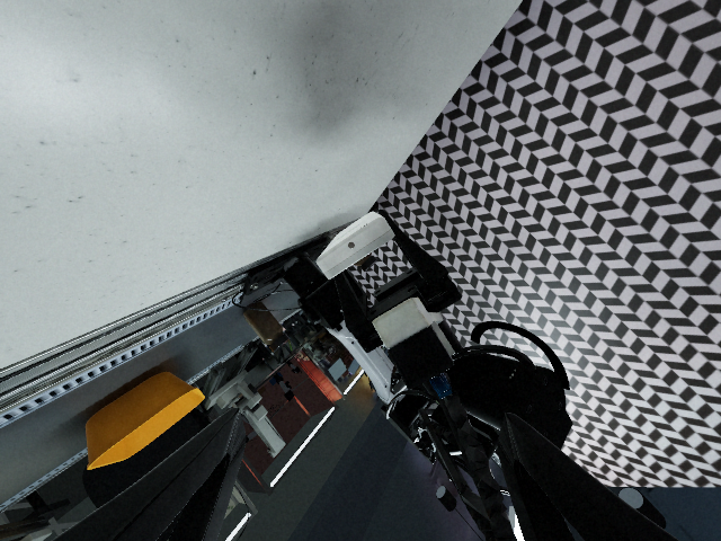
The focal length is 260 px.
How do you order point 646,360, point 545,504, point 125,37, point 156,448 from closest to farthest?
1. point 545,504
2. point 125,37
3. point 646,360
4. point 156,448

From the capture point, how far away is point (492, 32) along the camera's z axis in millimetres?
376

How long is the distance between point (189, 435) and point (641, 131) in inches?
82.21

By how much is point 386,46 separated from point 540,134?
378 millimetres

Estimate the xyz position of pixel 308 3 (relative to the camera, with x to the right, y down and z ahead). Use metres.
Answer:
(-0.034, -0.173, 0.166)

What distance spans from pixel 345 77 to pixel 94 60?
18.2 centimetres

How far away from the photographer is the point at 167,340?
40.8cm

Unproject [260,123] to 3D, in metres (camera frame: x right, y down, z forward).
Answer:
(-0.082, -0.121, 0.212)

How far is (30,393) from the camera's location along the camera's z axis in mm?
270

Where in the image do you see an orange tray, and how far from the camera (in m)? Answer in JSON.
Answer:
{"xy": [166, 397], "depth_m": 0.437}

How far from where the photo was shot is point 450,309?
0.709 meters

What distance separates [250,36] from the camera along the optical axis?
0.517 ft

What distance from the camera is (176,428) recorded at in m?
1.423

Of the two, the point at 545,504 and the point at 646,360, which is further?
the point at 646,360

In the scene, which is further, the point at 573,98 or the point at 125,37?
the point at 573,98

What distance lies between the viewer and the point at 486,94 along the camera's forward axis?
48.9 cm

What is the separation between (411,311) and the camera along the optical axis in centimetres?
15.2

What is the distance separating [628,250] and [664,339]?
188 mm
